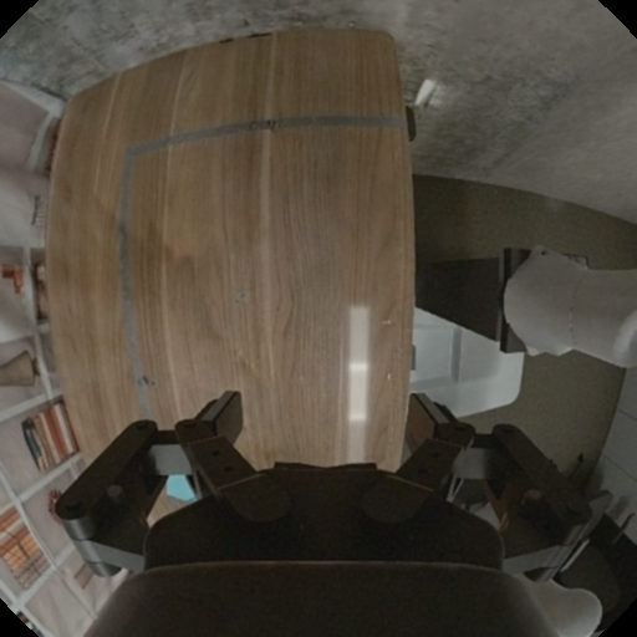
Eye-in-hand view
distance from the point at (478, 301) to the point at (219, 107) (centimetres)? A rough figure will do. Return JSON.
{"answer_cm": 57}
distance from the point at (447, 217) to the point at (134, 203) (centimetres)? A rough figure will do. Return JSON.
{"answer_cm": 124}
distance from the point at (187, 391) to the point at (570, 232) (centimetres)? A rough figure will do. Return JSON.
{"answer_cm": 190}
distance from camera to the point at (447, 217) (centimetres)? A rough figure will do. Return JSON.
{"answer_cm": 120}
